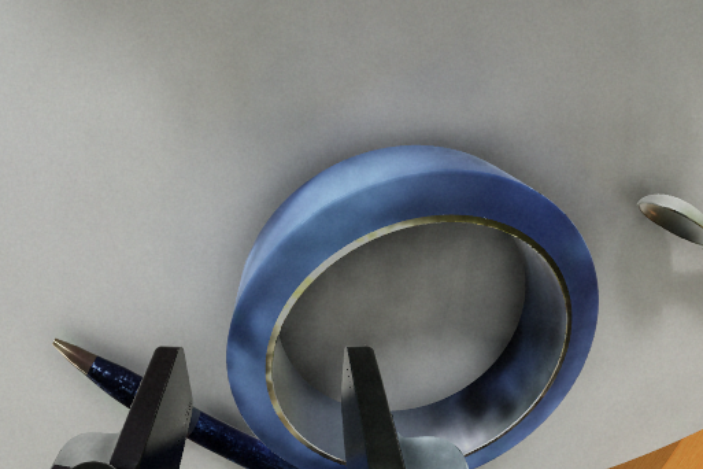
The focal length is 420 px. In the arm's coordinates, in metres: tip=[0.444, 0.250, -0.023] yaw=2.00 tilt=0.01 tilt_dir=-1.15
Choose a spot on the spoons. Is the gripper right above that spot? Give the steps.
Spoons: at (668, 214)
Spot straight below the gripper: (269, 336)
Error right in the picture ≈ 0.124 m
Error up in the picture ≈ 0.042 m
Picture right, in the arm's axes = (cos(yaw), sin(yaw)) = (cos(2.00), sin(2.00)) = (-0.416, 0.909)
Picture up, in the arm's axes = (-sin(yaw), cos(yaw)) = (-0.909, -0.416)
Move = error right × picture right + error up × picture up = 0.124 × (-0.416, 0.909) + 0.042 × (-0.909, -0.416) = (-0.090, 0.095) m
New position = tip + move = (0.444, 0.250) + (-0.090, 0.095) = (0.354, 0.345) m
Length of the move = √((-0.090)² + 0.095²) = 0.131 m
Lined up (within 0.02 m)? 0.131 ≥ 0.02, so no
